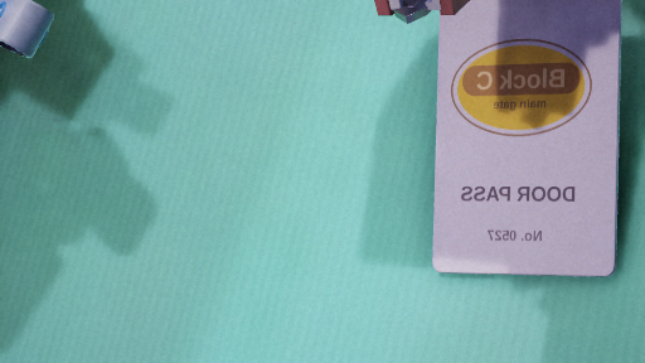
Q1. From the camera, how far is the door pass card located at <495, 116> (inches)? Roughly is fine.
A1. The door pass card located at <495, 116> sits about 20 inches away.

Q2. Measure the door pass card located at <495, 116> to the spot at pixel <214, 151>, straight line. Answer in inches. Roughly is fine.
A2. Somewhere around 4 inches.

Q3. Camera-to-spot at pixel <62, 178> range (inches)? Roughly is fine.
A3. Roughly 23 inches.

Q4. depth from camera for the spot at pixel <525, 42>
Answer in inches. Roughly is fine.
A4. The depth is 20 inches.

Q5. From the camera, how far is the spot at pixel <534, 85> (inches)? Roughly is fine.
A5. 20 inches or so.

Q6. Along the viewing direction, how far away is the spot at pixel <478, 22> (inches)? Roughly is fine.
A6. Estimated at 20 inches.

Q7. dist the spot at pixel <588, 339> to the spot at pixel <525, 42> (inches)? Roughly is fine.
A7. roughly 3 inches

